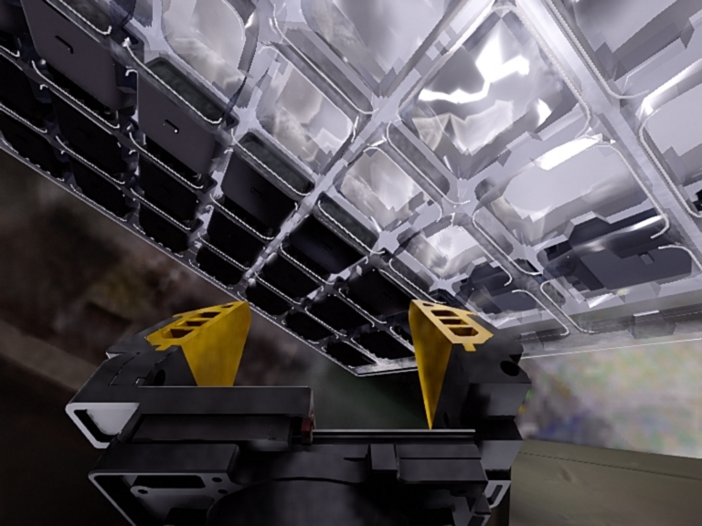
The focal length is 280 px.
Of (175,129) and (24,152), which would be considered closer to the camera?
(175,129)

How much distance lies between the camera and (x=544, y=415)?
0.461m

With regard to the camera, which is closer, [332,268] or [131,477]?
[131,477]

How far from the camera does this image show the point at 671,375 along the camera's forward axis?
0.958ft

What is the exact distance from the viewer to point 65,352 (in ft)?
0.856

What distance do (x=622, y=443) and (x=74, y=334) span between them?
730 mm

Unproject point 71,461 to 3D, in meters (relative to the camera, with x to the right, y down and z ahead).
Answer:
(-0.235, 0.167, 0.238)

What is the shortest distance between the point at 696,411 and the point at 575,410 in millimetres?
122

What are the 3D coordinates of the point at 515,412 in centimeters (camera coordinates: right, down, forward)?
(5.7, 5.2, 9.8)

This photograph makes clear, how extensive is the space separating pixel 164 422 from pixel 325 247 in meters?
0.133

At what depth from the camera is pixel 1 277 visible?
25.6cm

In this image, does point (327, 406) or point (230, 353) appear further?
point (327, 406)

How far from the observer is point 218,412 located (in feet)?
0.253

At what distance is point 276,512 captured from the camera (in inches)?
2.49

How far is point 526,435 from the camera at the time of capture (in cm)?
54.8

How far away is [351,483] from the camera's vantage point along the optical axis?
0.070 meters

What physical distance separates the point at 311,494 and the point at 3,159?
0.439 meters

